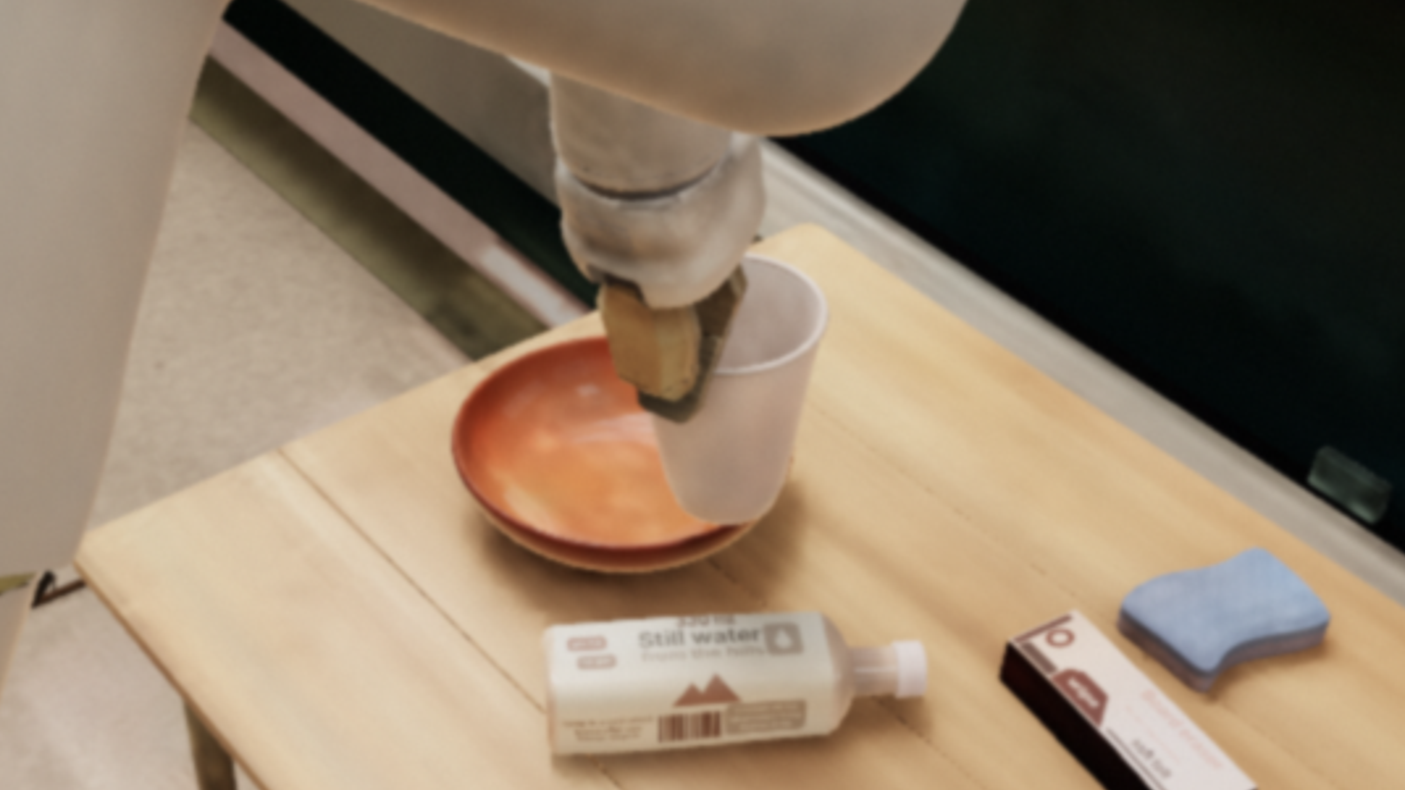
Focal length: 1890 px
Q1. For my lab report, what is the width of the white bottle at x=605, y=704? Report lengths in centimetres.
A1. 7.0

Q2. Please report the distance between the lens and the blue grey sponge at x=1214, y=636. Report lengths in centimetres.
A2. 108.1

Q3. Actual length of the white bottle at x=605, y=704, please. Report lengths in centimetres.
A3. 19.4

